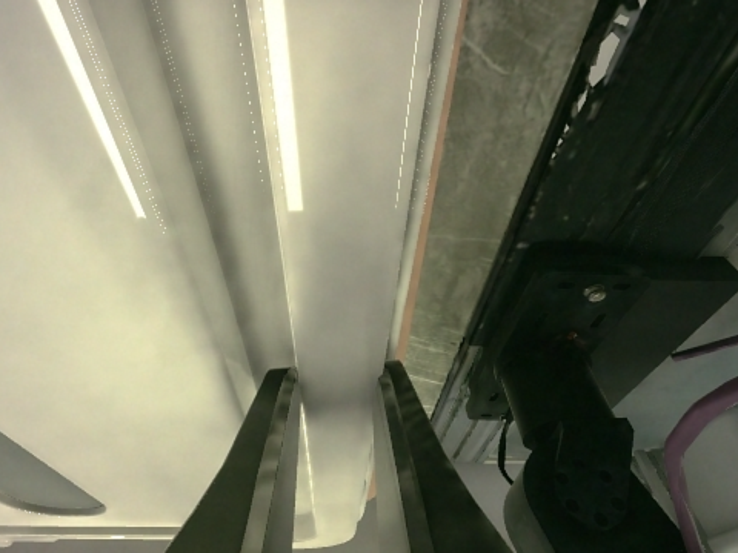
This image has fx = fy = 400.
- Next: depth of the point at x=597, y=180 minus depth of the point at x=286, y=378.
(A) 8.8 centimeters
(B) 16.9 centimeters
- B
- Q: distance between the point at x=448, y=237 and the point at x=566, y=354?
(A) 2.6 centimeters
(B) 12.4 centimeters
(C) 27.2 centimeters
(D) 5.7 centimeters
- B
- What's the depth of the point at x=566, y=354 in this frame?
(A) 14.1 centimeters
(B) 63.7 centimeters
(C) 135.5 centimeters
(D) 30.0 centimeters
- D
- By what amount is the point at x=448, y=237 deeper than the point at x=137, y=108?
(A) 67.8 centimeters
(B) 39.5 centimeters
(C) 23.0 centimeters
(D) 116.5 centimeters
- C
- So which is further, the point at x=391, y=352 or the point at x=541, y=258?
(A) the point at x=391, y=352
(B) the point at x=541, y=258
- B
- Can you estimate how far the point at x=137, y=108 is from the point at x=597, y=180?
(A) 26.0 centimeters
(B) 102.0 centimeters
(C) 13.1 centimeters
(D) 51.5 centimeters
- A
